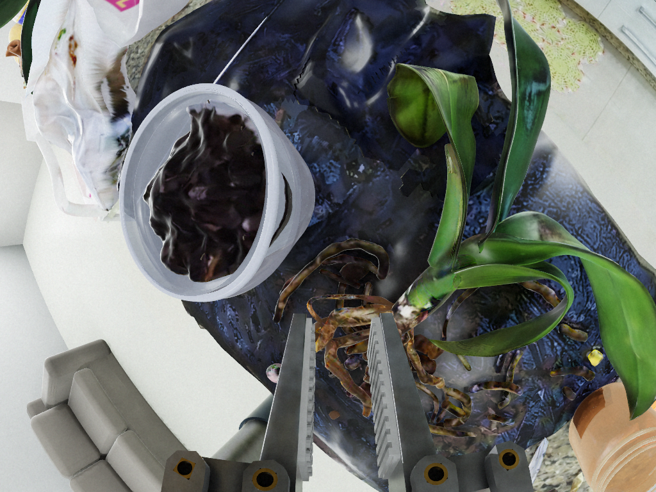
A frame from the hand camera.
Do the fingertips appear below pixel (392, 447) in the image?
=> No.
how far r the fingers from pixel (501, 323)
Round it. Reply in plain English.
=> From the fingertips, the distance to pixel (501, 323) comes to 18 centimeters.
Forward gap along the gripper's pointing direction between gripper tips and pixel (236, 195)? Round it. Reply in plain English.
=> The remaining forward travel before the fingers are even with pixel (236, 195) is 12 centimeters.
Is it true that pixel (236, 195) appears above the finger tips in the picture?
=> Yes.
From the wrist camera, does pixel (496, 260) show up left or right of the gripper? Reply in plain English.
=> To bring the tool in line with pixel (496, 260), nudge it right.
